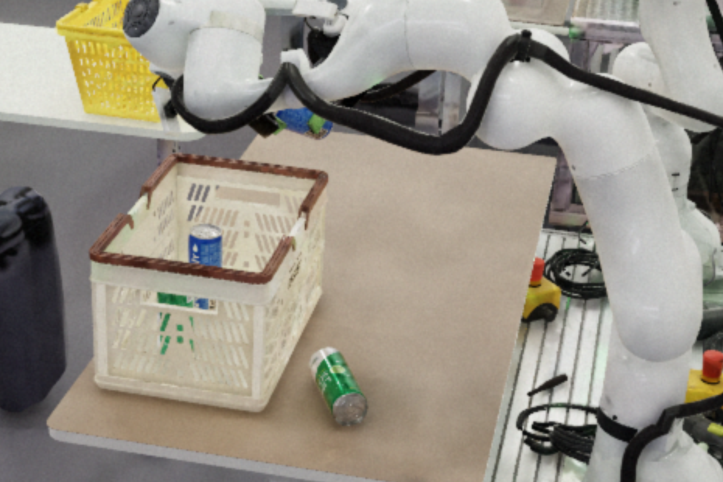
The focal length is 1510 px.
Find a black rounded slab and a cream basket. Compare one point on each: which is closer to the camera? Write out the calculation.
Black rounded slab: at (14, 314), depth ≈ 358.0 cm
Cream basket: at (230, 372), depth ≈ 216.1 cm
Comparison: 216.1 < 358.0
Closer: cream basket
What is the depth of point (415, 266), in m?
2.51
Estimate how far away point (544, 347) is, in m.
2.56
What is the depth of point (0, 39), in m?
3.48
